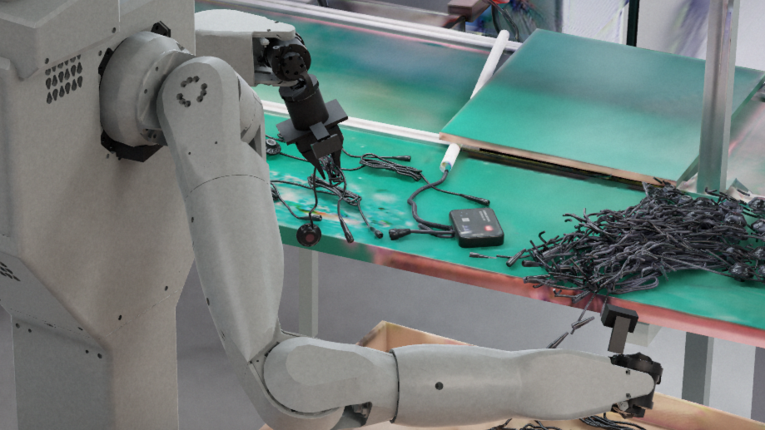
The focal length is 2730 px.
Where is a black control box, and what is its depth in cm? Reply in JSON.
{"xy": [465, 226], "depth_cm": 442.5}
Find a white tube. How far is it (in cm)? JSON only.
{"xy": [484, 78], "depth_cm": 494.7}
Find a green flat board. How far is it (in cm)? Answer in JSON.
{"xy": [618, 87], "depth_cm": 489.5}
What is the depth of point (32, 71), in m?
3.45
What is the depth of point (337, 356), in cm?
339.3
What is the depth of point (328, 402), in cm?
337.8
